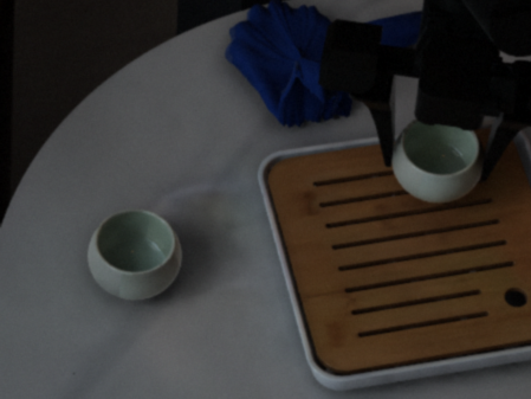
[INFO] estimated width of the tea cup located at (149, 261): 0.07 metres
